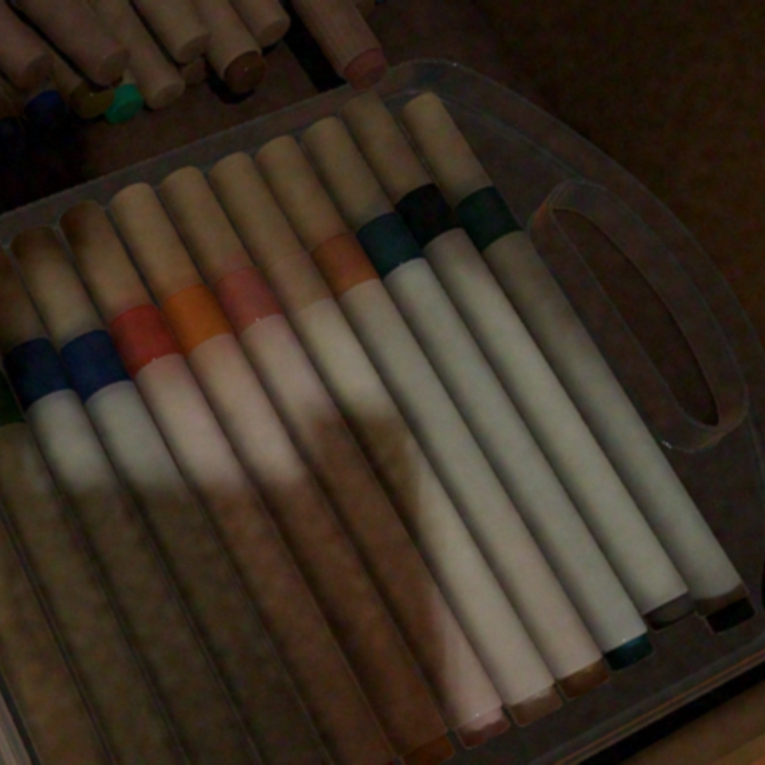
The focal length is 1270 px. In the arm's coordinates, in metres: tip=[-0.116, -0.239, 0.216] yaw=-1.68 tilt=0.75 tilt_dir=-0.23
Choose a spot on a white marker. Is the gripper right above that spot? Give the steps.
White marker: at (313, 641)
Going straight down, the gripper lands at: (98, 753)
Error right in the image: about 0.038 m
Error up in the image: about 0.019 m
Image right, in the arm's axes = (cos(yaw), sin(yaw)) = (cos(-1.68), sin(-1.68)) = (-0.109, -0.994)
Image up, in the arm's axes = (-sin(yaw), cos(yaw)) = (0.994, -0.109)
Move = error right * image right + error up * image up = 0.038 * (-0.109, -0.994) + 0.019 * (0.994, -0.109) = (0.015, -0.040) m
Target = tip + move = (-0.116, -0.239) + (0.015, -0.040) = (-0.101, -0.279) m
Distance to move = sqrt(0.015^2 + (-0.040)^2) = 0.043 m
Lined up (within 0.02 m)? 0.043 >= 0.02, so no
